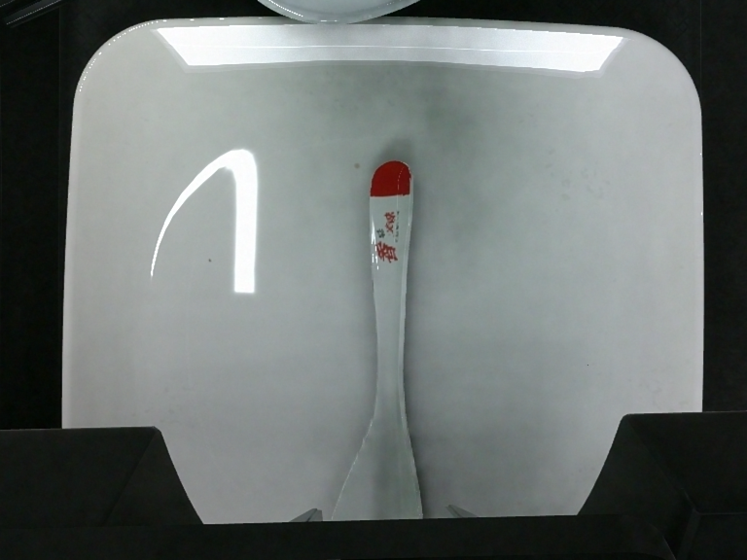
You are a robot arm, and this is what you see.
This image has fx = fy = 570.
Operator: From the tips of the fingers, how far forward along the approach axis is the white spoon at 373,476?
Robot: Looks like 5.9 cm.
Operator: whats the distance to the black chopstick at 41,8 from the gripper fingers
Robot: Looks like 20.8 cm.
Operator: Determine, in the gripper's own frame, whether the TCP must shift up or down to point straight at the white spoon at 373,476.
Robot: The gripper should go down.
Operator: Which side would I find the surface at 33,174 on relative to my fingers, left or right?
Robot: I'd say left.
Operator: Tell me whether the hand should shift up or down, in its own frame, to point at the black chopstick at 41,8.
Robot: It's up.
